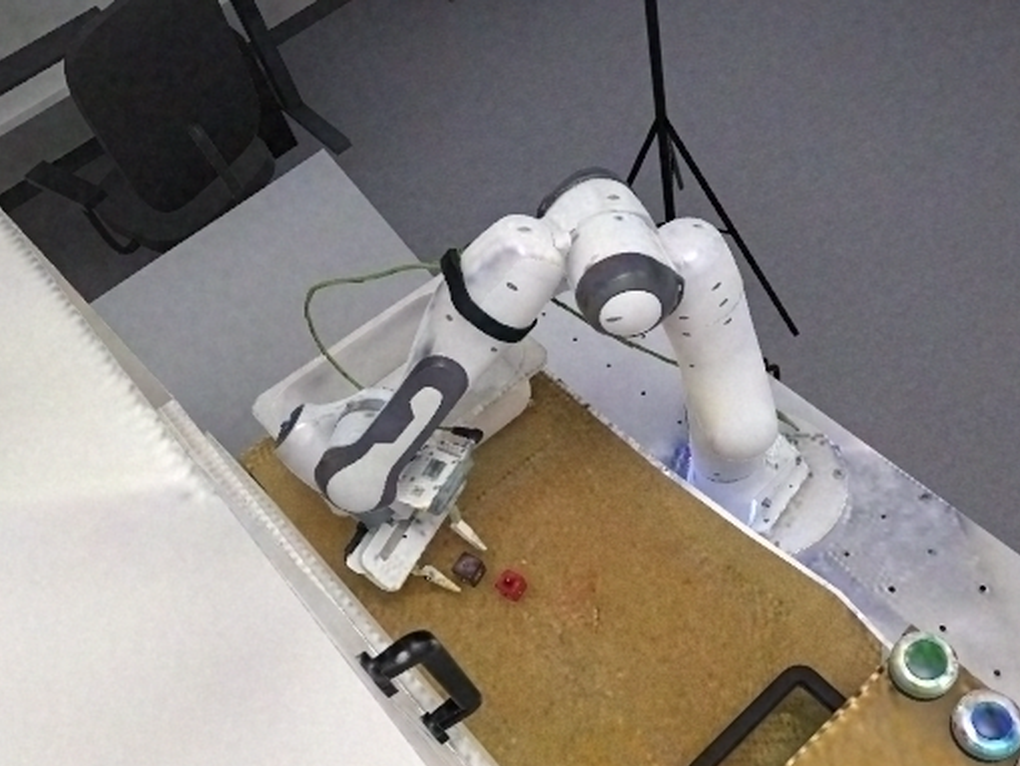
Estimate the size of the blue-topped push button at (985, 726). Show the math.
Physical span ≈ 7.7 cm
Opposite edges: (961, 751), (1013, 699)
Span in pixels = √((1013 − 961)² + (751 − 699)²) = 74 px
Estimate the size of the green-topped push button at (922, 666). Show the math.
Physical span ≈ 7.2 cm
Opposite edges: (887, 666), (957, 666)
Span in pixels = 957 − 887 = 70 px
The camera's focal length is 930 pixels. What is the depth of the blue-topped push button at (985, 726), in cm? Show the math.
Depth = focal length × physical span ÷ span in pixels = 930 × 7.7 ÷ 74 = 96.8 cm
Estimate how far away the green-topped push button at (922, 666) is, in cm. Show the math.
Depth = focal length × physical span ÷ span in pixels = 930 × 7.2 ÷ 70 = 95.7 cm
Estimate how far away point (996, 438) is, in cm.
254.9
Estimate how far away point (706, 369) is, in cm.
119.3
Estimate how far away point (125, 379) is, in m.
0.851
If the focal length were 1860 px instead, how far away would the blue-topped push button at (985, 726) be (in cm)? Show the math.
Depth = focal length × physical span ÷ span in pixels = 1860 × 7.7 ÷ 74 = 193.5 cm
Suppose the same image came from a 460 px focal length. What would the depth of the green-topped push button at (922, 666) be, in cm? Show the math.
Depth = focal length × physical span ÷ span in pixels = 460 × 7.2 ÷ 70 = 47.3 cm
